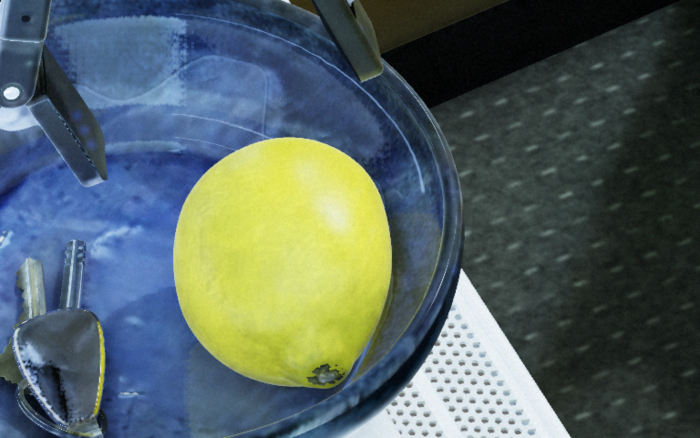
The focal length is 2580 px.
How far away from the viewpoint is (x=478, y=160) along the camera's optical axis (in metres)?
1.845

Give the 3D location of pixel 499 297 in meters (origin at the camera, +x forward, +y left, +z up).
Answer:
(1.764, -0.103, -0.054)

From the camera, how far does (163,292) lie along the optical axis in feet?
2.594

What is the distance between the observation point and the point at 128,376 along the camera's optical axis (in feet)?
2.524

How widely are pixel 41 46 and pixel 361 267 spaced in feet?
0.393

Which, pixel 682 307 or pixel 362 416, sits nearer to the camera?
pixel 362 416

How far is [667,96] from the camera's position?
1.884 m

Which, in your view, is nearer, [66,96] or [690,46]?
[66,96]

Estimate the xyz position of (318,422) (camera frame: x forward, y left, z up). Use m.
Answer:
(0.690, 0.008, -0.055)

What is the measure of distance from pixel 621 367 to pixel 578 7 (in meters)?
0.300

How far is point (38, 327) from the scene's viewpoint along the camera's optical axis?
75.8cm

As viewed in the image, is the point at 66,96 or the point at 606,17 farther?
the point at 606,17

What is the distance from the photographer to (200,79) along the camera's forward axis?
0.807 m

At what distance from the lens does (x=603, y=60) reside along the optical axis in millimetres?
1907

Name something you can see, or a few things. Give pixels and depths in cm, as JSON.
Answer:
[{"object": "lemon", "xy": [303, 229], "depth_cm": 71.9}, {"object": "keychain", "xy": [66, 369], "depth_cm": 75.3}]

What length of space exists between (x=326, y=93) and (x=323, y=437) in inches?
5.50

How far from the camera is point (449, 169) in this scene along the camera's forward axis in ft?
2.442

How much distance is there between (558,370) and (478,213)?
0.146 m
